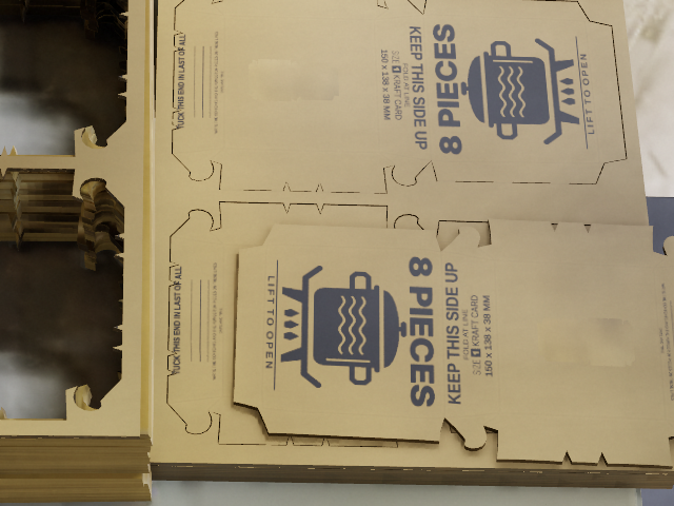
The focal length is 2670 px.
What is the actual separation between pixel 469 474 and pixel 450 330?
0.12 meters

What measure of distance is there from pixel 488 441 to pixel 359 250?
0.20 m

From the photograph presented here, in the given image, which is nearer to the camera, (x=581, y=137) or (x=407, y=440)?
(x=407, y=440)

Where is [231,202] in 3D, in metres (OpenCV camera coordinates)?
(-0.086, -0.040, 2.161)

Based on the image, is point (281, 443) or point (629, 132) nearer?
point (281, 443)

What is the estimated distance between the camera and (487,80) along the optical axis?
225.8 centimetres

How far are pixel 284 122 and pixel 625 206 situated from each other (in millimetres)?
289

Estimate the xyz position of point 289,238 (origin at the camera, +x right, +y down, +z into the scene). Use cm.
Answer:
(-3.8, -1.1, 213.8)

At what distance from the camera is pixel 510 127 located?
7.314 ft

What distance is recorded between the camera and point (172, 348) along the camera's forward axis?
81.57 inches

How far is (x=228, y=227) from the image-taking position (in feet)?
7.04

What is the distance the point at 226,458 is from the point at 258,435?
0.03 m

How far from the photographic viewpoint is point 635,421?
205.4 cm

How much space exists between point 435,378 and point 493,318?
76mm

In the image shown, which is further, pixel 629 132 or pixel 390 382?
pixel 629 132

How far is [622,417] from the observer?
2.06m

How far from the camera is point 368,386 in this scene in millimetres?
2057

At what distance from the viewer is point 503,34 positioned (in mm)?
2291

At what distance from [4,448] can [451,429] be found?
34.4cm

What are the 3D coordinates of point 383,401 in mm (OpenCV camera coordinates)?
(36, 113, 2050)

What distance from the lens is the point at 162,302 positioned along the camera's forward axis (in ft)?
6.88
